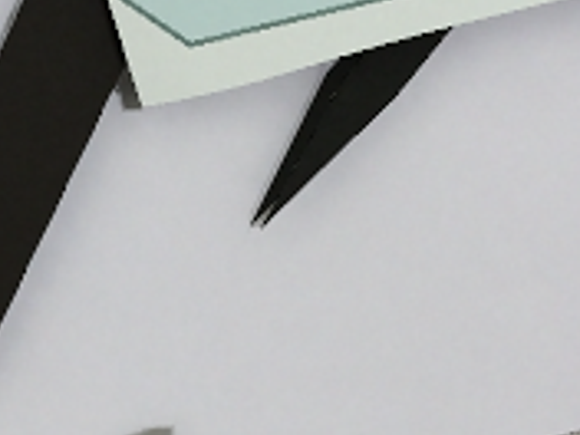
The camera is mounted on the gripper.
Prompt: Now find how far point (x=505, y=406) is from the black tweezers at (x=357, y=93). [m] Answer in JSON.
Response: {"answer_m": 0.065}

Prompt: the depth at the black tweezers at (x=357, y=93)? [m] Answer in JSON.
Response: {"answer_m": 0.306}

Prompt: Distance of point (x=24, y=397) from the lens? [m] Answer in JSON.
Response: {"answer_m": 0.337}

